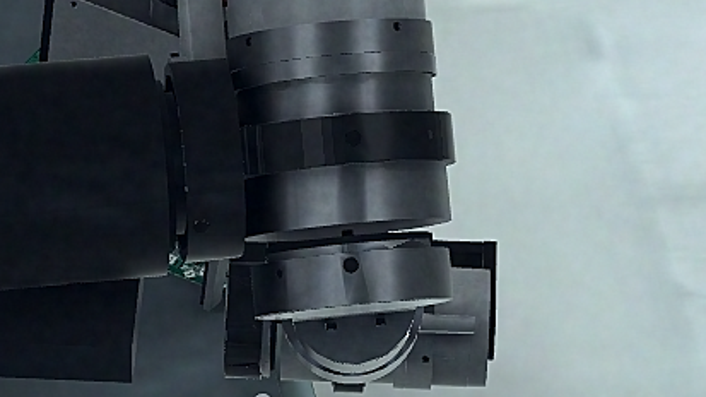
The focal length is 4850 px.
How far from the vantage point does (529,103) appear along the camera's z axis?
125.85 inches

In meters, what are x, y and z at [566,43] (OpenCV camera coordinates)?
(0.143, -0.104, 3.244)

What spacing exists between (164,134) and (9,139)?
0.215ft

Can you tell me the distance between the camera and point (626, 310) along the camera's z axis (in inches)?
119.95

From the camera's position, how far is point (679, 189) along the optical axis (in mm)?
3135

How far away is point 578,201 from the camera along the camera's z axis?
123.00 inches

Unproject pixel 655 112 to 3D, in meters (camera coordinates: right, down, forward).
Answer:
(0.199, -0.057, 3.193)

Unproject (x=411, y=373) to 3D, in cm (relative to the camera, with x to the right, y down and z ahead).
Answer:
(2.9, 8.7, 241.0)

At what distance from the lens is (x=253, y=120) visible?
6.651 ft

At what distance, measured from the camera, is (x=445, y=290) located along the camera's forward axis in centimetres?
202.9

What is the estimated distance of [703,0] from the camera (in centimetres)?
328.2

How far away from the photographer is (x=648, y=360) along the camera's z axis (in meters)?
3.013

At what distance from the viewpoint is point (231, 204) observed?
200.6cm
